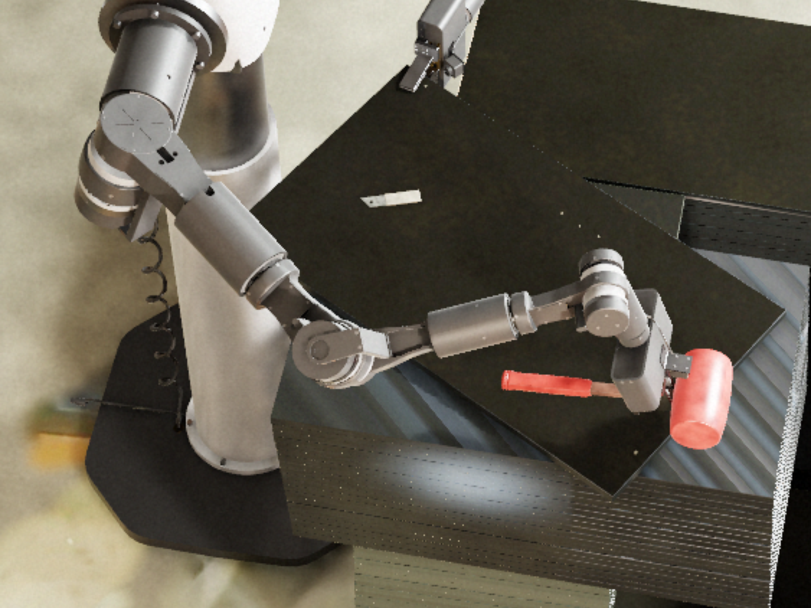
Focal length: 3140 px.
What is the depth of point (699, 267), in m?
4.40
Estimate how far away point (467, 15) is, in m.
4.67
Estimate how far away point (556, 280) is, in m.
4.38
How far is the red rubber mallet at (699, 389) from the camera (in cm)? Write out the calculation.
True span ≈ 13.4 cm
Endpoints: (699, 348), (699, 449)
Span in pixels = 449 - 348 = 101 px
Distance = focal length * true span / span in pixels = 3140 * 13.4 / 101 = 416.6 cm
